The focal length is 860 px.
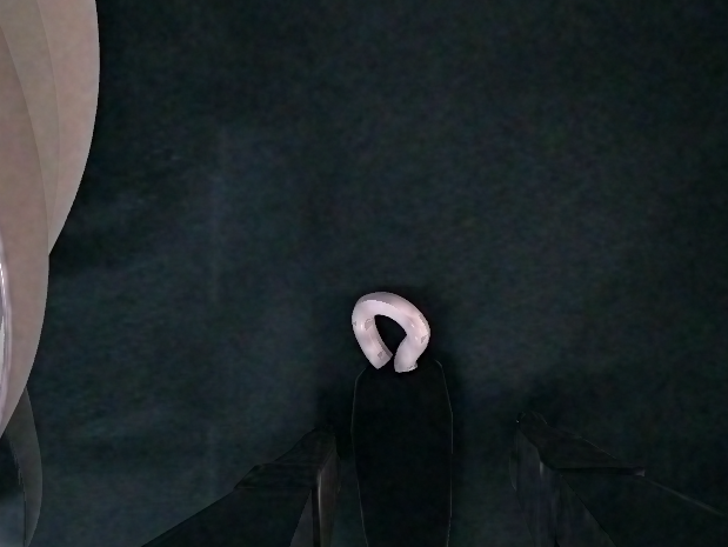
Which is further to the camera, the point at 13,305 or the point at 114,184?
the point at 114,184

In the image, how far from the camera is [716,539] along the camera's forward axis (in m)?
0.091

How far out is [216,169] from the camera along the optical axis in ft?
0.406

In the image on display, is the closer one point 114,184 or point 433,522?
point 114,184

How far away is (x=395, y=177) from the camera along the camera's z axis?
0.405 ft

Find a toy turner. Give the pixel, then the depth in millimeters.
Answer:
[418,519], 150 millimeters

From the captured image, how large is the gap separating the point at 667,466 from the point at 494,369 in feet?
0.133

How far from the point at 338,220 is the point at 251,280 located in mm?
18

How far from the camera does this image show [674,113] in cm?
11.6

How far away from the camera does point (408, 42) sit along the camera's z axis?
11.2cm

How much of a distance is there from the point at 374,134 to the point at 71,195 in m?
0.041

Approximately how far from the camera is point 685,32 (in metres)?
0.110

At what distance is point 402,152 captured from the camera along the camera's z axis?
4.77 inches

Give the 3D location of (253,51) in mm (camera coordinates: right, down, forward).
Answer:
(-14, -29, 114)

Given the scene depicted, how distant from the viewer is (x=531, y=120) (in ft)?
0.387

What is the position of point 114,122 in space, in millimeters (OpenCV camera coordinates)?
(-34, -20, 120)

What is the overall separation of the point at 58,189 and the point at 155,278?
0.141 feet

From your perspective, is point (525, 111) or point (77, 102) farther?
point (525, 111)
